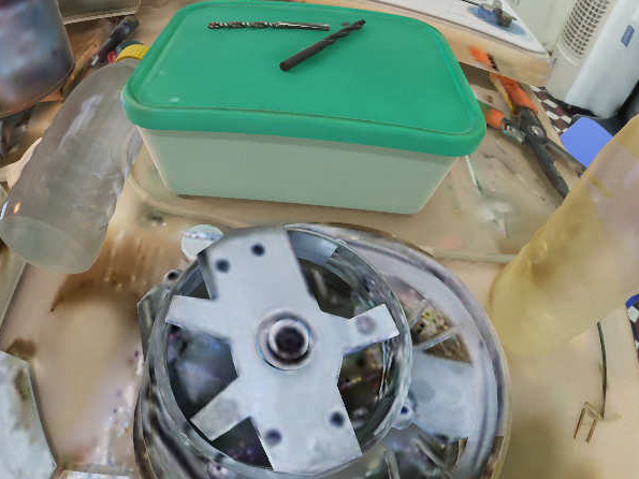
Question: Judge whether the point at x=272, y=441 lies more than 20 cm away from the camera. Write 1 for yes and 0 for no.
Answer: 0

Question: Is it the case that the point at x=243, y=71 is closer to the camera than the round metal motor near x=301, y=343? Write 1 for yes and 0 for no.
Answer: 0

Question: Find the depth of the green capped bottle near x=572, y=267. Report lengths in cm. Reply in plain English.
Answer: Along the camera's viewing axis, the green capped bottle near x=572, y=267 is 12.3 cm out.

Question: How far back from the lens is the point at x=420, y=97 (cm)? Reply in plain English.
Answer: The depth at the point at x=420, y=97 is 17.2 cm.

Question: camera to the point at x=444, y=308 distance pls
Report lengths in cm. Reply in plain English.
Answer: The distance between the lens and the point at x=444, y=308 is 15.4 cm.

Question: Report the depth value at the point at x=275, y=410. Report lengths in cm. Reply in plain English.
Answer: The camera is separated from the point at x=275, y=410 by 9.7 cm.

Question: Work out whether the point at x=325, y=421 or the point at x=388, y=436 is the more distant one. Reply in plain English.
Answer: In terms of distance to the camera, between the point at x=325, y=421 and the point at x=388, y=436 the larger belongs to the point at x=388, y=436.

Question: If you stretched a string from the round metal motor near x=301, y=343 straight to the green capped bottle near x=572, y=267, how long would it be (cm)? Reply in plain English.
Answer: Measured point to point, the round metal motor near x=301, y=343 and the green capped bottle near x=572, y=267 are 10.2 cm apart.

